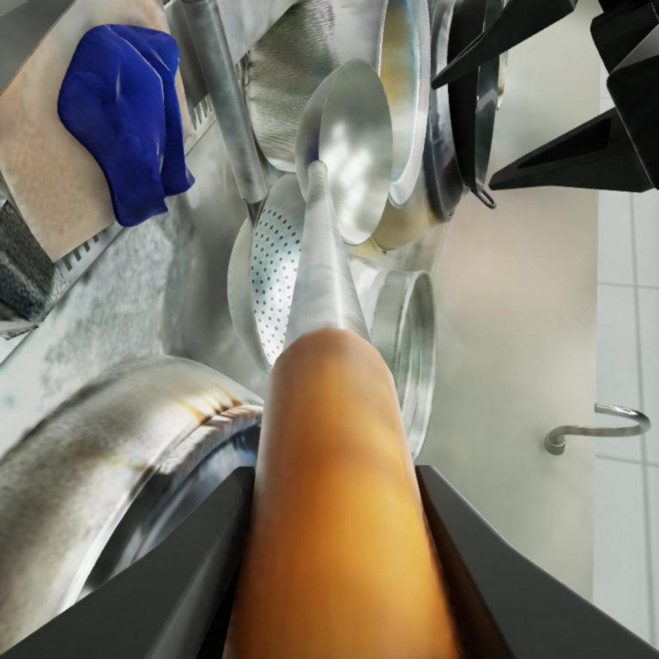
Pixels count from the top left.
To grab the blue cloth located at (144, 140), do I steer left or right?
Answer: left
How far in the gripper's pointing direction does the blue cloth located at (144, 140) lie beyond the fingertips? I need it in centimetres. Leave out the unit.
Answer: 32.8
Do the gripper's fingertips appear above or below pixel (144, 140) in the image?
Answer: below
